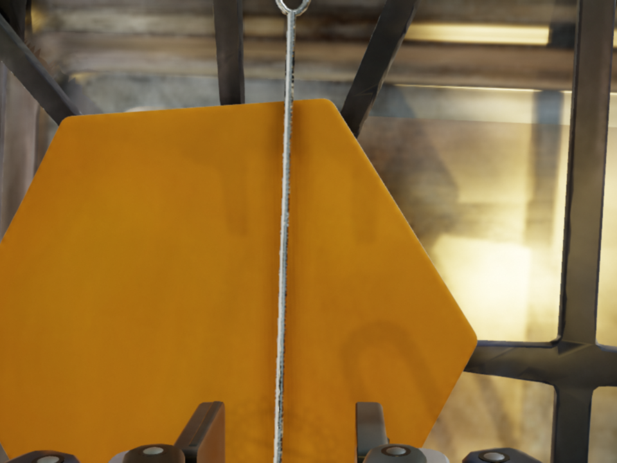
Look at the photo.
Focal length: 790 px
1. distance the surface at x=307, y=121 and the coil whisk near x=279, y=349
0.079 meters
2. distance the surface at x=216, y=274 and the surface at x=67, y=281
0.056 meters
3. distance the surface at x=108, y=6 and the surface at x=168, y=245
0.122 meters
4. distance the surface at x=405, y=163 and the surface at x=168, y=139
0.116 meters
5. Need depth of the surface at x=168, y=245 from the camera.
0.286 meters
